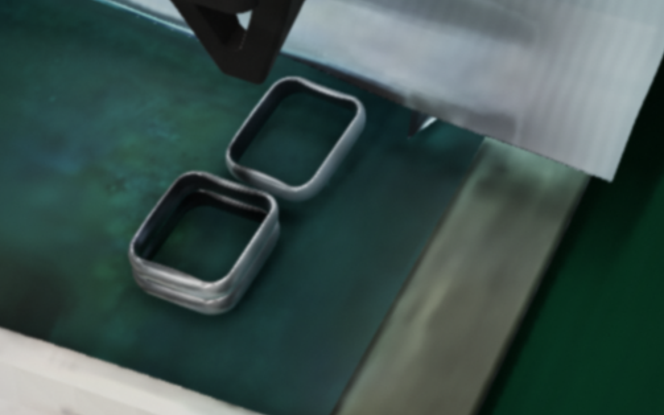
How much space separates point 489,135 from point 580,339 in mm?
75

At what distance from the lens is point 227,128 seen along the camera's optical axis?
510 mm

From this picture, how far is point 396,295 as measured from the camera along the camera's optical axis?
45.6 cm

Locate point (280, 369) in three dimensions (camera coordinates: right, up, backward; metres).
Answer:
(-0.016, -0.051, -0.439)

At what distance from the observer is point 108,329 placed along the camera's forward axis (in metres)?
0.452

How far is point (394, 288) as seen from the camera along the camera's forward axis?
458 millimetres

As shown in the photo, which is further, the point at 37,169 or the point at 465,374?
the point at 37,169

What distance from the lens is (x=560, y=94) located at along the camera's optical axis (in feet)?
1.557

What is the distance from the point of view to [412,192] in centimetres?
48.6

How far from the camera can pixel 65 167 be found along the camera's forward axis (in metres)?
0.501

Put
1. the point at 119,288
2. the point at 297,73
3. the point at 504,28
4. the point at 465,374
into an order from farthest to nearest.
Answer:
the point at 297,73 > the point at 504,28 > the point at 119,288 > the point at 465,374

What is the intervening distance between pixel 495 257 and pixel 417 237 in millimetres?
27

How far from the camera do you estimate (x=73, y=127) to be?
20.24 inches

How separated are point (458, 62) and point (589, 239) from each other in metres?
0.076

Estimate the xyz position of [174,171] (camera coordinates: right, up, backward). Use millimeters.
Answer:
(-56, 13, -497)

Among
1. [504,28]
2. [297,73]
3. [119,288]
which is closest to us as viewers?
[119,288]

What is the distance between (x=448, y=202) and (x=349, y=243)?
38mm

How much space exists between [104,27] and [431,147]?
0.143m

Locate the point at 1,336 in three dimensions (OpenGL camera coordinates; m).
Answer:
(-0.100, -0.039, -0.423)

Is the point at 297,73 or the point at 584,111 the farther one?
the point at 297,73

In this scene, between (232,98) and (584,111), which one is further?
(232,98)

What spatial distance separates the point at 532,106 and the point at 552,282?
0.060m

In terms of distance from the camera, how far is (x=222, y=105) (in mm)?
519
